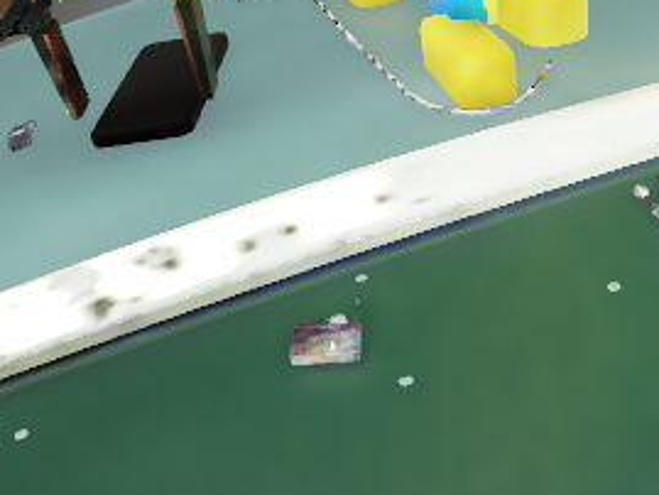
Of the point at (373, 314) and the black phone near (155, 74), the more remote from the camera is the black phone near (155, 74).
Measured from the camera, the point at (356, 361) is 32.7 centimetres away.
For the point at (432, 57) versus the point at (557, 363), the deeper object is the point at (432, 57).
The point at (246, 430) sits 30.6 centimetres from the camera.
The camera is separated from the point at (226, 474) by 29.0 centimetres.
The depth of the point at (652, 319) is 32.0 centimetres.
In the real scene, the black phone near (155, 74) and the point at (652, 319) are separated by 40.5 centimetres, point to point.
